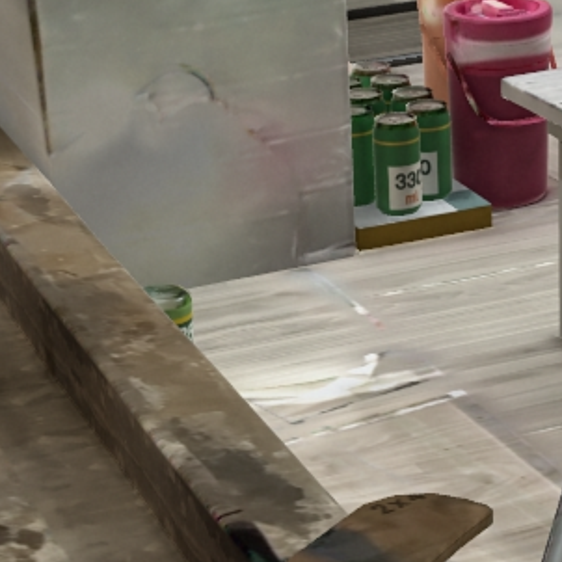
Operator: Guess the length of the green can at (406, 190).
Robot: 0.13 m
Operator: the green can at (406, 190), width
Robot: 0.06 m
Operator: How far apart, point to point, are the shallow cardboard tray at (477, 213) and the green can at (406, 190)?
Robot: 0.10 m
